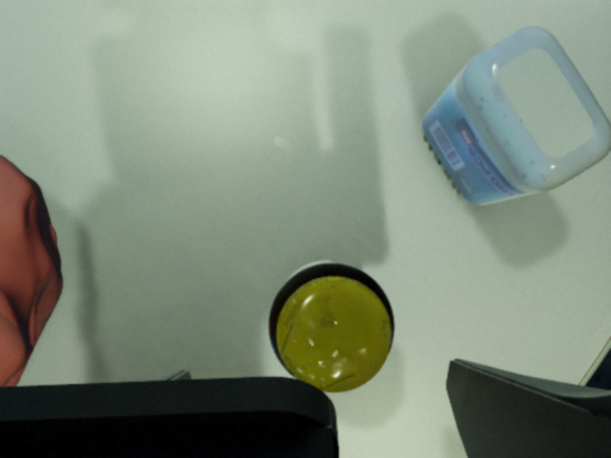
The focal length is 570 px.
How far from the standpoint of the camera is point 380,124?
0.309 meters

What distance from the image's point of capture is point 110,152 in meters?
0.309

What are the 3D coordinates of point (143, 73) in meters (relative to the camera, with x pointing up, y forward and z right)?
(0.086, 0.311, -0.089)

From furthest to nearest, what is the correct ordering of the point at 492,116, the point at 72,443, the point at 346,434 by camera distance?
the point at 346,434, the point at 492,116, the point at 72,443

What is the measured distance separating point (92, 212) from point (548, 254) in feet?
0.814

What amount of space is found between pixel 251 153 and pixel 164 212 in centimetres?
5.7

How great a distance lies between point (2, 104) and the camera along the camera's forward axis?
0.311 m

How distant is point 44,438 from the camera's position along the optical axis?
40 millimetres

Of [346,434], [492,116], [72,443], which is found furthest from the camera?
[346,434]

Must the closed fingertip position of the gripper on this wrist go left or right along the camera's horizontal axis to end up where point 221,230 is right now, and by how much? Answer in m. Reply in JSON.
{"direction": "left", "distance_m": 0.050}

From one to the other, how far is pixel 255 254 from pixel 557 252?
0.163m

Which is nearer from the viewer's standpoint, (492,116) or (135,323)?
(492,116)

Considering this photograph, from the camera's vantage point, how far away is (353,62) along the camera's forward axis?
311 mm

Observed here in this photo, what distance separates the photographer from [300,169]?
1.012ft

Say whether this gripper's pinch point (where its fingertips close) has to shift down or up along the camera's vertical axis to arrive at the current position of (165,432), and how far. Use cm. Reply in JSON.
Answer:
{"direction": "up", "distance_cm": 2.8}

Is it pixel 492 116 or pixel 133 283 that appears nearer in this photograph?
pixel 492 116

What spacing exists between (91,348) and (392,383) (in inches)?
6.41

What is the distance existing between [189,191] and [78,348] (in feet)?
0.340

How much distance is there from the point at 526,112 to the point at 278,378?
19.6cm

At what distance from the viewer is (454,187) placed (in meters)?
0.308

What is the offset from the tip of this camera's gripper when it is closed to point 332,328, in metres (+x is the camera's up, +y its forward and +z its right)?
(0.008, 0.034, 0.005)

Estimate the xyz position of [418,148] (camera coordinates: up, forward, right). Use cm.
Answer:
(4.4, 30.9, 6.1)

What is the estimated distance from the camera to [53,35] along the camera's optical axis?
12.29 inches

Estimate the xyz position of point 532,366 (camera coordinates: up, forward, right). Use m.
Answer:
(-0.074, 0.303, 0.122)

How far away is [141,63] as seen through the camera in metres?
0.311

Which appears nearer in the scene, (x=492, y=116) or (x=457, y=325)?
(x=492, y=116)

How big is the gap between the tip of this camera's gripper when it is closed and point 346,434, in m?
0.158
